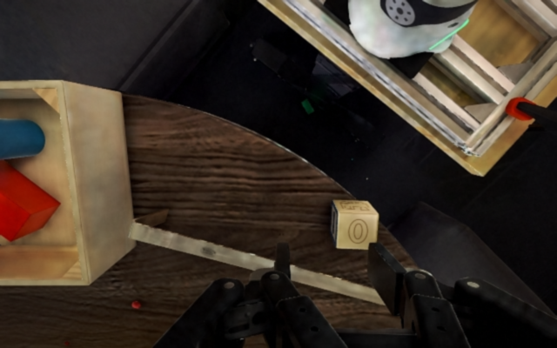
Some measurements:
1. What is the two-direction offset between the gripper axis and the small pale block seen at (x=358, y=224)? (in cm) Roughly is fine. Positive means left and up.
(-3, +0)
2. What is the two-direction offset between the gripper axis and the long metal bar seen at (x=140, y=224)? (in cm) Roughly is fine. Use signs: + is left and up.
(+13, +1)
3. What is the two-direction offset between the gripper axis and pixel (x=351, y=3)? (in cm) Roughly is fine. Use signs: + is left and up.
(-7, +25)
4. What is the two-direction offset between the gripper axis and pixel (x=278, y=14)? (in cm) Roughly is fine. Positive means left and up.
(+3, +26)
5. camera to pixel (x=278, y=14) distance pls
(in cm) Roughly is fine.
46
